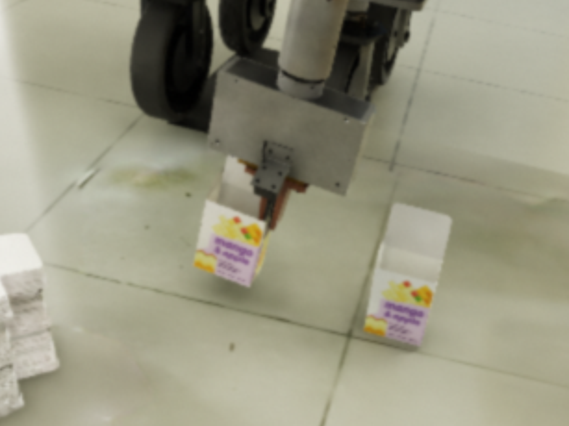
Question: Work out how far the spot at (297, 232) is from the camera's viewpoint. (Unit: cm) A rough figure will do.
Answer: 95

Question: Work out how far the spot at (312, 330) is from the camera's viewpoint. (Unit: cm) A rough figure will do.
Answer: 80

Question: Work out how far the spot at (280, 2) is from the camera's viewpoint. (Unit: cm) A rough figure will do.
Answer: 169

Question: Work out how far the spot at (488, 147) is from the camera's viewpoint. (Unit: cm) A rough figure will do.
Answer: 119

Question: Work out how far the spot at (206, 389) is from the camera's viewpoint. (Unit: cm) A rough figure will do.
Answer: 72

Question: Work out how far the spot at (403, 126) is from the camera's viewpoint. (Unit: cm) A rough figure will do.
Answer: 123

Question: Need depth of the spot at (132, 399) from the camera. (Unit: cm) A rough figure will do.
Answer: 71

